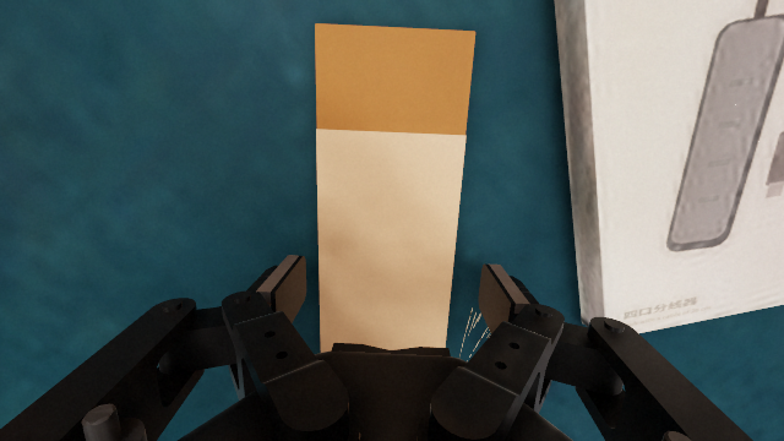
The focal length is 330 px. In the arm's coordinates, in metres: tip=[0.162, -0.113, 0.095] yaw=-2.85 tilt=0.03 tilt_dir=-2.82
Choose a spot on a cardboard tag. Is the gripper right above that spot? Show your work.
Cardboard tag: at (382, 92)
Going straight down, the gripper lands at: (392, 265)
Error right in the image ≈ -0.008 m
Error up in the image ≈ 0.082 m
Image right, in the arm's axes = (cos(yaw), sin(yaw)) = (cos(-2.85), sin(-2.85)) = (-0.958, -0.287)
Image up, in the arm's axes = (-sin(yaw), cos(yaw)) = (0.287, -0.958)
Move = error right × image right + error up × image up = -0.008 × (-0.958, -0.287) + 0.082 × (0.287, -0.958) = (0.031, -0.076) m
Goal = tip + move = (0.162, -0.113) + (0.031, -0.076) = (0.193, -0.189) m
Length of the move = √(0.031² + (-0.076)²) = 0.082 m
Lined up (within 0.02 m)? 0.082 ≥ 0.02, so no
